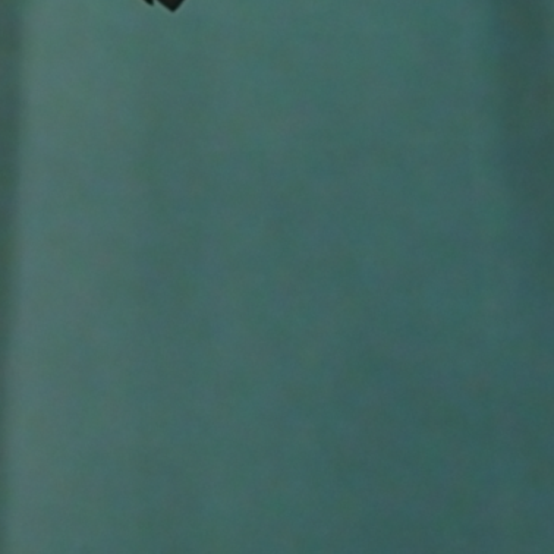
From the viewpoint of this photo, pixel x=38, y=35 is 56.6 cm away.
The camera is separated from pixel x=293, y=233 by 53.4 cm.
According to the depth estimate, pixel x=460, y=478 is 48.6 cm from the camera.
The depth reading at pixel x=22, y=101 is 54.9 cm.
